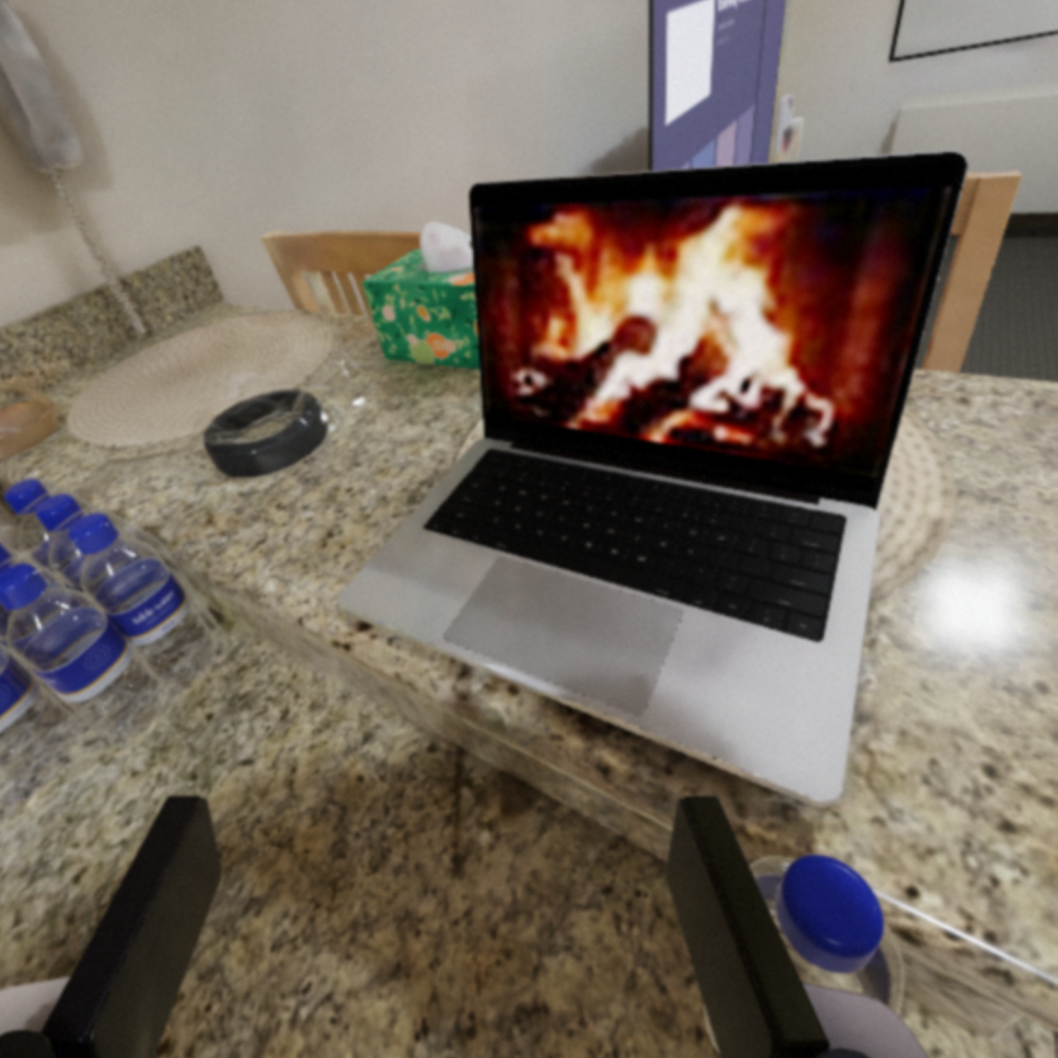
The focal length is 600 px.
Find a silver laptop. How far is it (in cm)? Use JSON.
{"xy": [709, 385], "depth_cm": 43.2}
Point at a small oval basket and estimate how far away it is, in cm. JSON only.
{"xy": [34, 418], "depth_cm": 81.9}
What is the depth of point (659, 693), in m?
0.327
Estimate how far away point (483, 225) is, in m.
0.476
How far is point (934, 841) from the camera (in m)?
0.267
